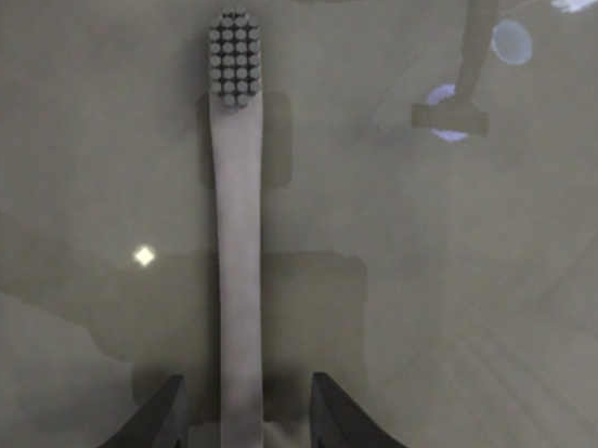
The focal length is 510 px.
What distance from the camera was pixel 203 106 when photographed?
0.351 feet

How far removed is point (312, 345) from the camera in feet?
0.386

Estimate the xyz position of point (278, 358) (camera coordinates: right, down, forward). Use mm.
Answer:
(-4, 31, 117)

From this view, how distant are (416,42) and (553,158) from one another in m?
0.044

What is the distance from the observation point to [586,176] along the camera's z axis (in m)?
0.119

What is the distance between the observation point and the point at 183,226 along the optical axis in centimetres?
11.0

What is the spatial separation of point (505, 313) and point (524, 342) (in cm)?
1.1

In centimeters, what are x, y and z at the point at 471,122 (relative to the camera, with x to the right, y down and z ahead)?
(4.0, -2.4, 11.4)

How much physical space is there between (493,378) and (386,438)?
0.201 ft

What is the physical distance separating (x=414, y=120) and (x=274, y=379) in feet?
0.223

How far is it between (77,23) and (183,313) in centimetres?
7.1

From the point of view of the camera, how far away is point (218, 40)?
0.302 feet

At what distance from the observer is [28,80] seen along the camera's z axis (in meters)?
0.102

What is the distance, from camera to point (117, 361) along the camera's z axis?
11.4 centimetres

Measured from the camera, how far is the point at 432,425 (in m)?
0.125

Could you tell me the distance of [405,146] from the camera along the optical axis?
0.370ft

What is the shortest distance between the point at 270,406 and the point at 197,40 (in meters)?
0.086

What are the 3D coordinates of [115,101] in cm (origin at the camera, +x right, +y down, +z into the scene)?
(-3.9, -2.7, 10.5)
